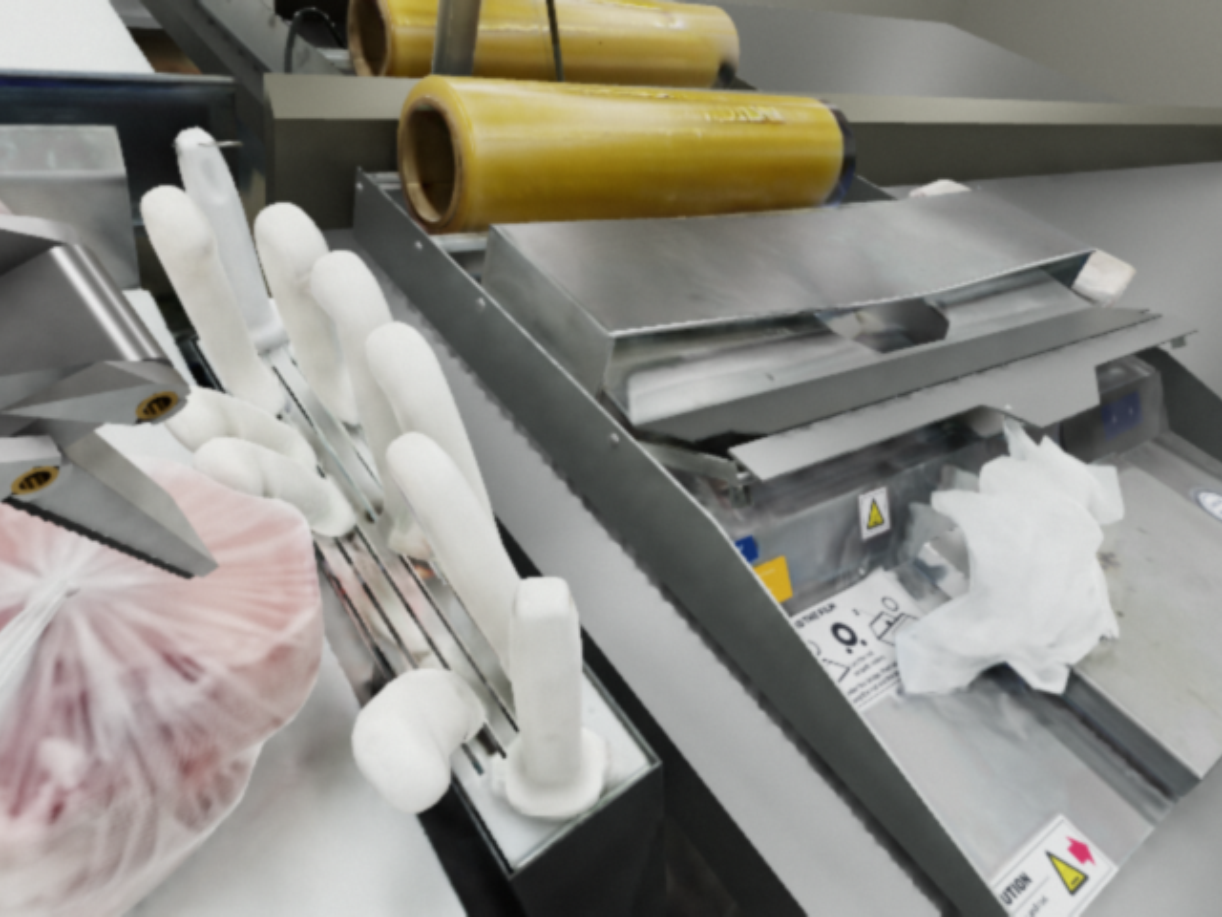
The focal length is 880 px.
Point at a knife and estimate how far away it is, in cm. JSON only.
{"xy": [411, 730], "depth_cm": 24.7}
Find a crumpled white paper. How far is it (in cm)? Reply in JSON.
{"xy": [1039, 631], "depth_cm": 40.1}
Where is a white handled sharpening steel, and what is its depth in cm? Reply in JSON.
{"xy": [541, 648], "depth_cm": 25.8}
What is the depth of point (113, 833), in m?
0.24
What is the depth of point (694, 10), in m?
0.88
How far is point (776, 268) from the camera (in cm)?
53.5
